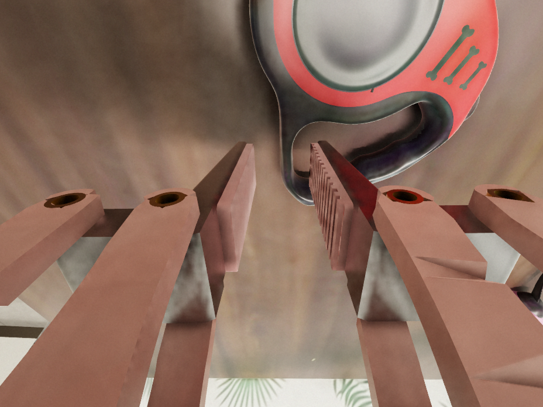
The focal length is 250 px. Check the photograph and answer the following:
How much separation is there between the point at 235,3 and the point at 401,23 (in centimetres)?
6.5

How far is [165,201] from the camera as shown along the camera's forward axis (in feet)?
0.153

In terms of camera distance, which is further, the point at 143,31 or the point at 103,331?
the point at 143,31

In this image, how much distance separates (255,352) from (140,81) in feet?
1.215

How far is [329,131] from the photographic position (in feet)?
0.443

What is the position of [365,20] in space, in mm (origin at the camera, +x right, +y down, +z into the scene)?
(31, -60, 78)

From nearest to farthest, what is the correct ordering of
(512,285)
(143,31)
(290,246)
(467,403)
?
(467,403) < (143,31) < (290,246) < (512,285)

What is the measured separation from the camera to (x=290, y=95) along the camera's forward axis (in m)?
0.095

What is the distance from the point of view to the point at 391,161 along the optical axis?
122 millimetres

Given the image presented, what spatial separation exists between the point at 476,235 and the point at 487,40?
0.084 m

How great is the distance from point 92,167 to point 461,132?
21.9 cm

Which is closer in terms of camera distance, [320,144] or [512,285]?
[320,144]

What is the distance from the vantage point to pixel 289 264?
219mm

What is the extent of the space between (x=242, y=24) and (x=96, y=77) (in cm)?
7.6

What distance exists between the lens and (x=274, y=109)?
0.128m

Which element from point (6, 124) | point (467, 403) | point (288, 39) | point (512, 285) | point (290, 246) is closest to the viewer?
point (467, 403)

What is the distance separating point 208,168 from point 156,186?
39mm

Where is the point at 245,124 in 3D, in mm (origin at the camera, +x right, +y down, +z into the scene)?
(-14, -43, 134)

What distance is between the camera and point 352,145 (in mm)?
140

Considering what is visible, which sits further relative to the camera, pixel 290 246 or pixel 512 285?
pixel 512 285

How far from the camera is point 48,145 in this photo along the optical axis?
5.74 inches

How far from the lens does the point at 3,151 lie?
149 mm

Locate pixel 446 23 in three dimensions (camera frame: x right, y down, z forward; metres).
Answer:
(0.058, -0.060, 0.078)
